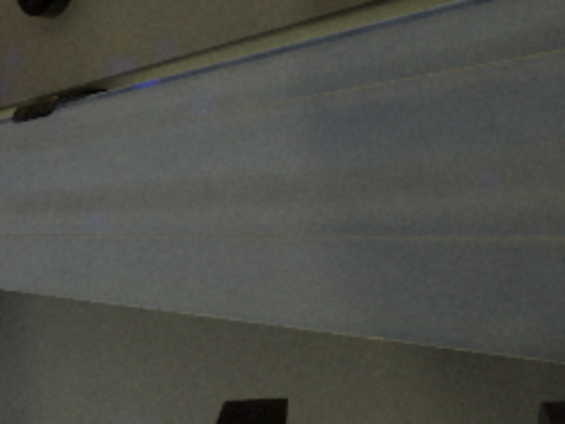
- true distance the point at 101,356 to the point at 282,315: 12.5cm
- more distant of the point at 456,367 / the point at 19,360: The point at 19,360
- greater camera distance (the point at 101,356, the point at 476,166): The point at 101,356
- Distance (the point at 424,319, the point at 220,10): 13.5cm
